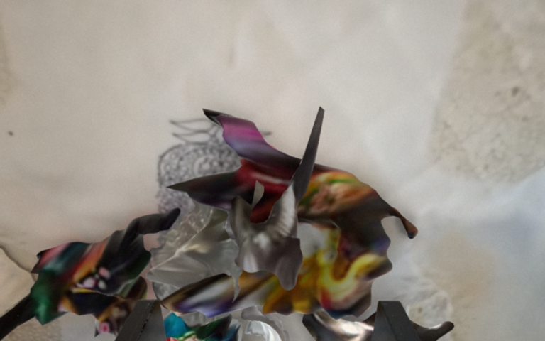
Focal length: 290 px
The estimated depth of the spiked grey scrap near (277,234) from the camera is 14.1cm.
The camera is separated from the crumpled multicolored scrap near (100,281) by 18.2cm.
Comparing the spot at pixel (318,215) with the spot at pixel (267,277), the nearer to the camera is the spot at pixel (318,215).
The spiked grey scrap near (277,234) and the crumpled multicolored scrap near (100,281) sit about 12.2cm from each other.
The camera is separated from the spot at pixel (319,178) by 16.7cm.
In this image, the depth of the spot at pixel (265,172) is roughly 15.8cm.
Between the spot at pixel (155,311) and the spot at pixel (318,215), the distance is 9.5cm.
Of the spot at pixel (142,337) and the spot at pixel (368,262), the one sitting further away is the spot at pixel (368,262).
